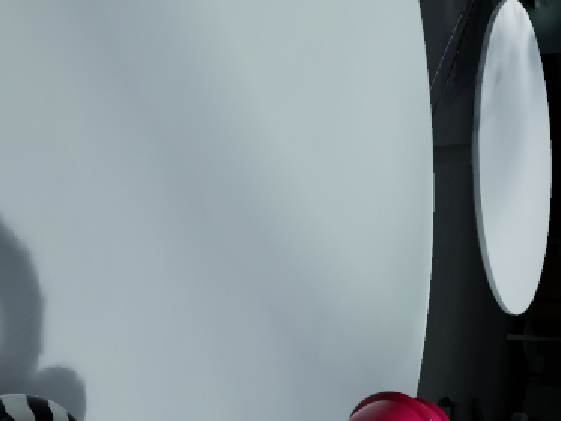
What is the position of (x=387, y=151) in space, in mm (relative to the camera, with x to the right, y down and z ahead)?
(105, -58, 798)

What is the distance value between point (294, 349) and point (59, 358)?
0.247 m

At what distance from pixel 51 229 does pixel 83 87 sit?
0.252 ft

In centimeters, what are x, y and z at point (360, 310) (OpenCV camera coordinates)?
(7.3, 9.2, 73.9)

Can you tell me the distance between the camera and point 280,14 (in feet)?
2.026

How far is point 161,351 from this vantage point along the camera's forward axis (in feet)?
1.599

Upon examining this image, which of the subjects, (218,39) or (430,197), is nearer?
(218,39)

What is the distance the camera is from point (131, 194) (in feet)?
1.534

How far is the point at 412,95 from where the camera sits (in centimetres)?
86.1

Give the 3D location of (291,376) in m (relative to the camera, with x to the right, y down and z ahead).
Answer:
(0.008, 0.129, 0.624)

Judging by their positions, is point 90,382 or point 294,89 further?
point 294,89

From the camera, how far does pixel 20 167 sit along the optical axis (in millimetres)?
399

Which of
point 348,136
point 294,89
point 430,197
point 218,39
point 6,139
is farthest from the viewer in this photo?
point 430,197

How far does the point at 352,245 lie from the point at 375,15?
22.1cm

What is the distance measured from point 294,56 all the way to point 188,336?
242 mm

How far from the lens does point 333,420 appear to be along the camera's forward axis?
2.255ft

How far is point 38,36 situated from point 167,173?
0.382ft

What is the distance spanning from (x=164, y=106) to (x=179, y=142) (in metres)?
0.025

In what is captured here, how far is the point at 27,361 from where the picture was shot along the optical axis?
1.309 feet

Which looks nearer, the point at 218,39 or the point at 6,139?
the point at 6,139

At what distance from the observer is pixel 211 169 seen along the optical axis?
53.6 centimetres

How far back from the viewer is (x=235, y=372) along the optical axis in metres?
0.556

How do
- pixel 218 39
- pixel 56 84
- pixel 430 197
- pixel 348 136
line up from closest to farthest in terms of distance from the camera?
pixel 56 84
pixel 218 39
pixel 348 136
pixel 430 197
